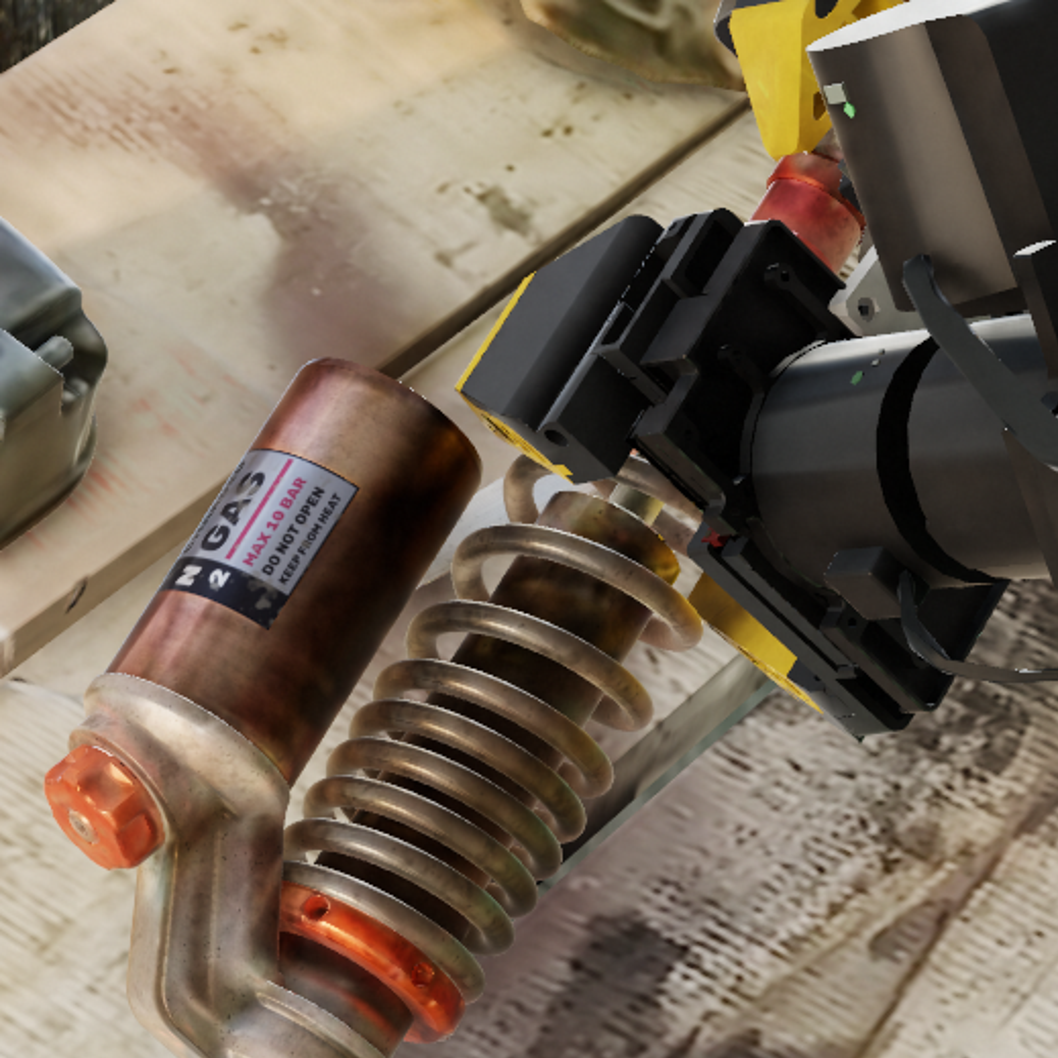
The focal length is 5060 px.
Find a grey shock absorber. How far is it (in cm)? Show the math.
Position in the image: (225, 928)
Edge pixels: (120, 648), (535, 905)
Apparent size = √((535 − 120)² + (905 − 648)²) = 488 px
Physical size ≈ 11.3 cm
Depth = focal length × physical size / apparent size = 5060 × 11.3 / 488 = 117.2 cm
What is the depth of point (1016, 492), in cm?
105.2
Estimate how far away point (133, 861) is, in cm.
112.1
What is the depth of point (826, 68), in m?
1.046
